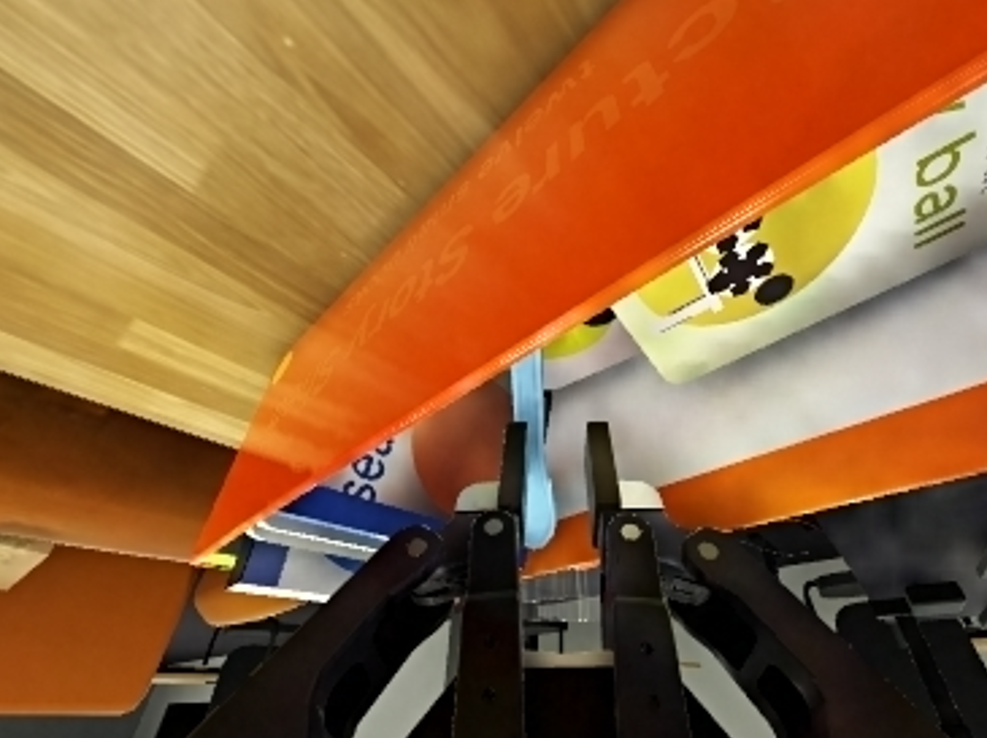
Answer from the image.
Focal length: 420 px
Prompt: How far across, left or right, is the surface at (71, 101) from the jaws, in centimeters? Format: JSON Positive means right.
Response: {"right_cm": -13.4}

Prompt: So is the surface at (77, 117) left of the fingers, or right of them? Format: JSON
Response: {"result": "left"}

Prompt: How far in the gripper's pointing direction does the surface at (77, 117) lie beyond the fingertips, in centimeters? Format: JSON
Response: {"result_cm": 2.9}

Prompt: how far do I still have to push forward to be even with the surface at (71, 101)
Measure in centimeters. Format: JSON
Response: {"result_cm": 2.7}

